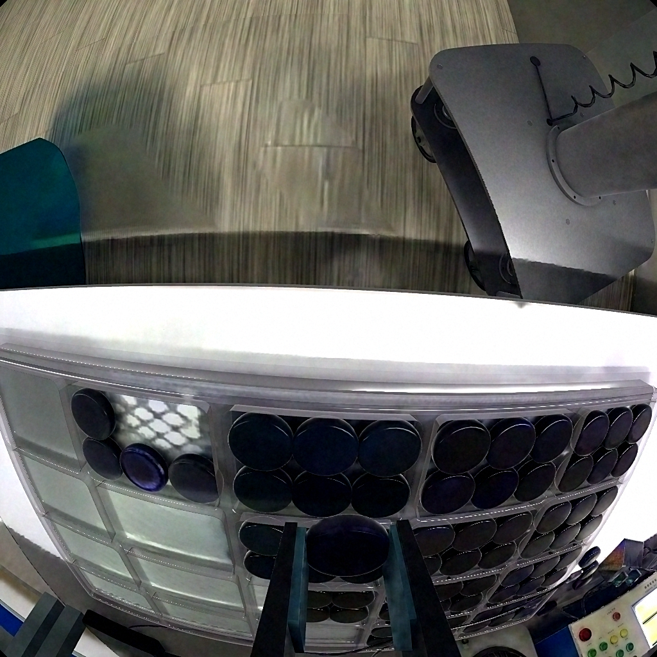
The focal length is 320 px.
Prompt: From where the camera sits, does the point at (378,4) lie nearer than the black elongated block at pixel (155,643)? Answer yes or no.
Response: No

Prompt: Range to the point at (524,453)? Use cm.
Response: 14.1 centimeters

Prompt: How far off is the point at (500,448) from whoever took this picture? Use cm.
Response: 14.0 centimeters

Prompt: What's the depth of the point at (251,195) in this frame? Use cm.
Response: 88.9 centimeters

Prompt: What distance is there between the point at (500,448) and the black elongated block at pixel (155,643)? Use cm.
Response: 54.0 centimeters

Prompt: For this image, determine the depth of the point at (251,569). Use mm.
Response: 160 millimeters

